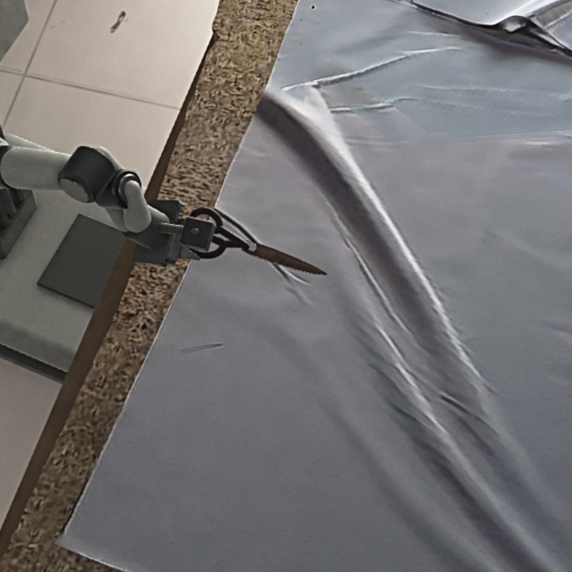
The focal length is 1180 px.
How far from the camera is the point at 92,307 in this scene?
8.521 ft

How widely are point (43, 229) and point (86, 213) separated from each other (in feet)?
0.34

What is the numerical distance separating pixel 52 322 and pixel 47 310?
3.0 cm

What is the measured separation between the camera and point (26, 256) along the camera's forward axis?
2652 millimetres

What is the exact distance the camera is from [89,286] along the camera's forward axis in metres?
2.62

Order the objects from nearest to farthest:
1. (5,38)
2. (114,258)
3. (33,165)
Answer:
1. (33,165)
2. (5,38)
3. (114,258)

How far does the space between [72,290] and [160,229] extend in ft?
3.00

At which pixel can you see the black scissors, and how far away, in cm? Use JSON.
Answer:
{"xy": [264, 251], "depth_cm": 185.1}

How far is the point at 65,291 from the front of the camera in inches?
102.73

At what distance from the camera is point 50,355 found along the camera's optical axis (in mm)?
2567

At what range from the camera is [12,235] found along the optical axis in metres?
2.62

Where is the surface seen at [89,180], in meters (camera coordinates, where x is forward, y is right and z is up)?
(1.639, -0.271, 0.146)

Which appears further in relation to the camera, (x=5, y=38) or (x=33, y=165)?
(x=5, y=38)

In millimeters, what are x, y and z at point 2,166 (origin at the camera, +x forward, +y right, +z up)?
(1732, -413, 174)

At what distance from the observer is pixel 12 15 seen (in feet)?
6.43

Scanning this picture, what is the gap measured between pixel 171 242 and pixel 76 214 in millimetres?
990

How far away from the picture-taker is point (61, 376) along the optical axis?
8.629ft
